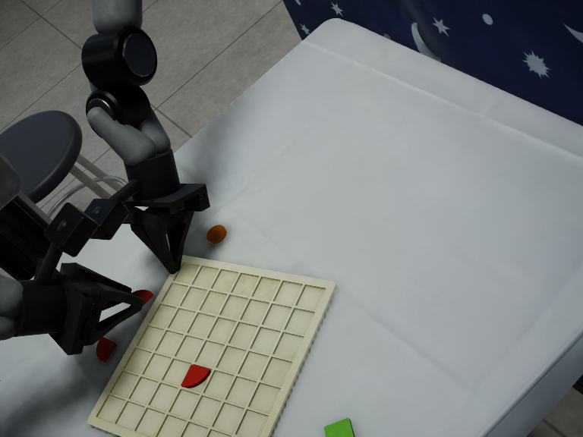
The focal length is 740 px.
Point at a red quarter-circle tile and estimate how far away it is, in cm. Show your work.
Pixel: (193, 381)
Opposite edges: (191, 388), (201, 367)
Span in pixels = sqrt((201 - 191)^2 + (388 - 367)^2) = 23 px
Actual span ≈ 2.4 cm
Depth = focal length * actual span / span in pixels = 740 * 2.4 / 23 = 77.2 cm
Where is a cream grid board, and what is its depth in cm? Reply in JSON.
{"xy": [187, 321], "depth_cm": 83.7}
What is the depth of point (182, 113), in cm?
242.3
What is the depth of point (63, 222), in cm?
74.0
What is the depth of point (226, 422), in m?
0.735
